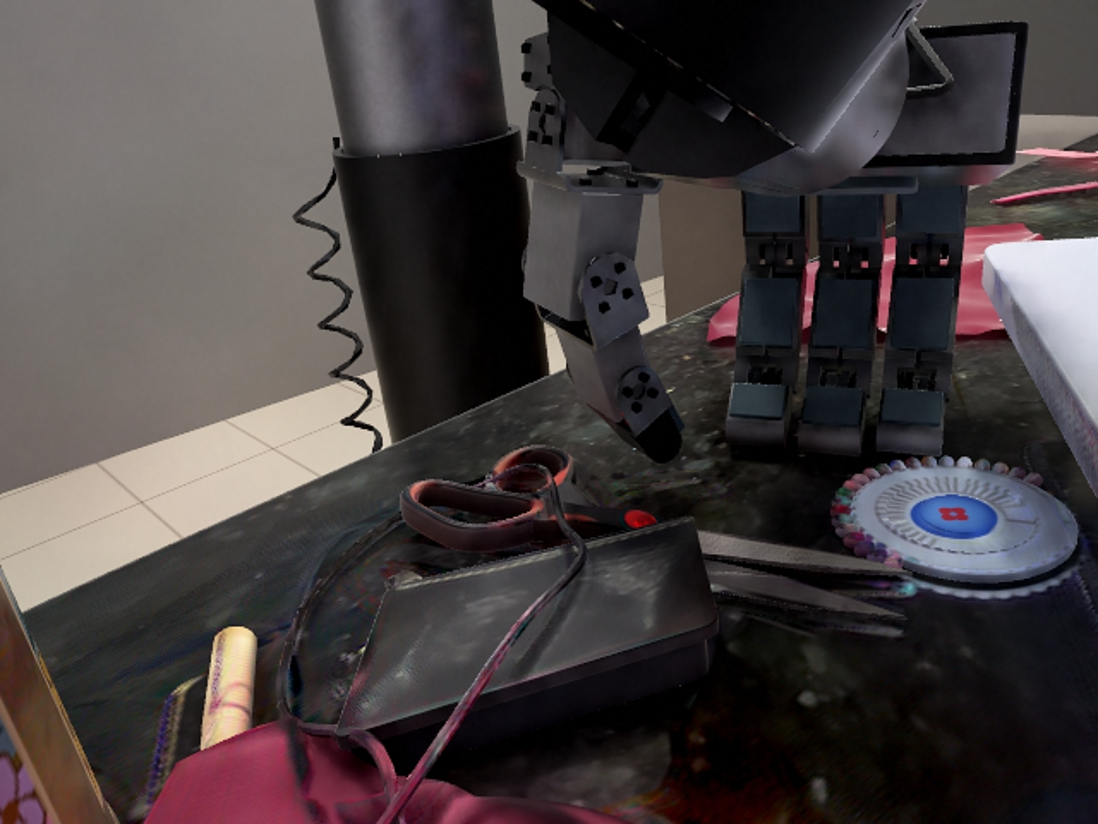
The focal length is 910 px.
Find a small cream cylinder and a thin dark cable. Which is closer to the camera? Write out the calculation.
Small cream cylinder: at (241, 648), depth ≈ 28.7 cm
Thin dark cable: at (429, 757), depth ≈ 21.0 cm
Depths: 21.0 < 28.7
Closer to the camera: thin dark cable
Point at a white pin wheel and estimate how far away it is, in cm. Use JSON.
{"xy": [915, 503], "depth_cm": 33.3}
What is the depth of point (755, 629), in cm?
28.5
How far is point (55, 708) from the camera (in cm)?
20.4
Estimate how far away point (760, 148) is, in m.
0.130
